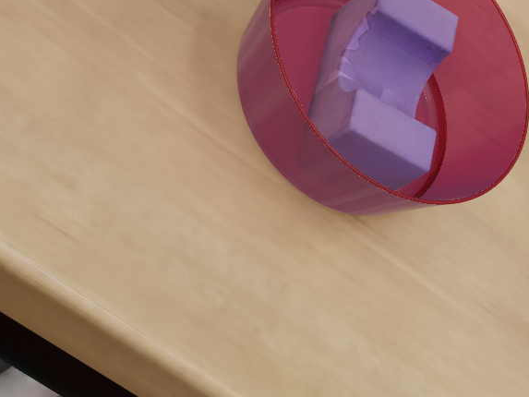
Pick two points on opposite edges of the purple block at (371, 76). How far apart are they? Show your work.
Real size: about 4.2 cm
Edge pixels: (320, 64), (422, 89)
Size in pixels = sqrt((422 - 320)^2 + (89 - 64)^2) = 105 px
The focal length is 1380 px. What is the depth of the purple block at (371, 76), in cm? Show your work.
Distance from the camera = focal length * real size / size in pixels = 1380 * 4.2 / 105 = 55.2 cm
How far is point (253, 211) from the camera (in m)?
0.511
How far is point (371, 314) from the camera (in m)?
0.524
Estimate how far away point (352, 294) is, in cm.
52.2
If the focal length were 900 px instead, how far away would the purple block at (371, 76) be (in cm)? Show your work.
Distance from the camera = focal length * real size / size in pixels = 900 * 4.2 / 105 = 36.0 cm
